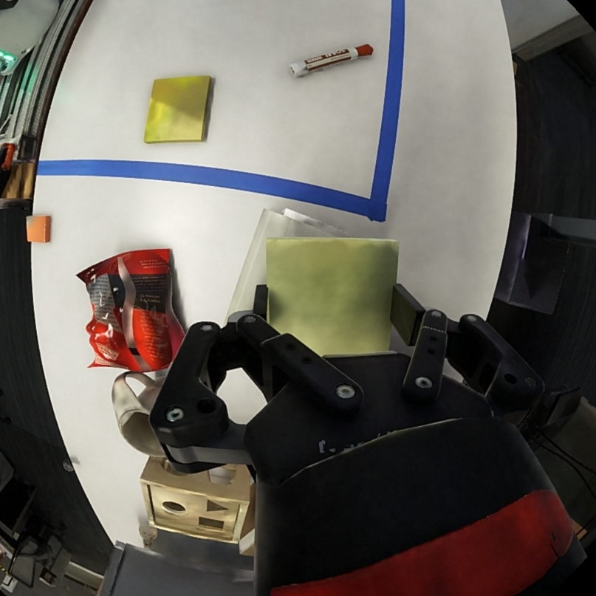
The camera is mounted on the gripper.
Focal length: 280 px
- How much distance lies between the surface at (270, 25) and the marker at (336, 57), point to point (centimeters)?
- 10.7 centimeters
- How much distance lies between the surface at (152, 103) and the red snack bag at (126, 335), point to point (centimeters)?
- 28.8 centimeters
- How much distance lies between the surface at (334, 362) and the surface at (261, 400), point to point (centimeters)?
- 33.6 centimeters
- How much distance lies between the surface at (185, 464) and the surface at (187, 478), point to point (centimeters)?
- 29.7 centimeters
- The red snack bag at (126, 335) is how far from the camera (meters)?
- 0.279 meters
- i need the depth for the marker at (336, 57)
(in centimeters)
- 26.3 centimeters
